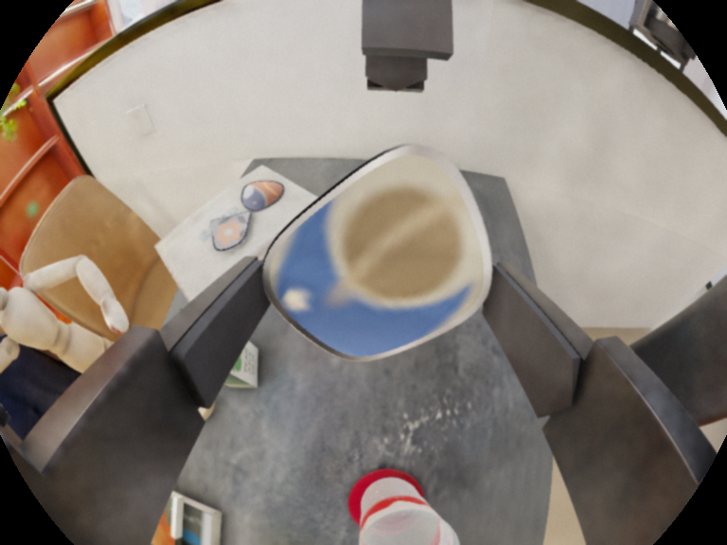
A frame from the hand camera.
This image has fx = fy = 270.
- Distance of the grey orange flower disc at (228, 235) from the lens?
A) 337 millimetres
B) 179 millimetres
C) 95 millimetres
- A
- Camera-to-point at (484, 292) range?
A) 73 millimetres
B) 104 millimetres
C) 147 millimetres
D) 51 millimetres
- A
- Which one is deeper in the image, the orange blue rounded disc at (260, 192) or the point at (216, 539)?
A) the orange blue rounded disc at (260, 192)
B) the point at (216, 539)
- A
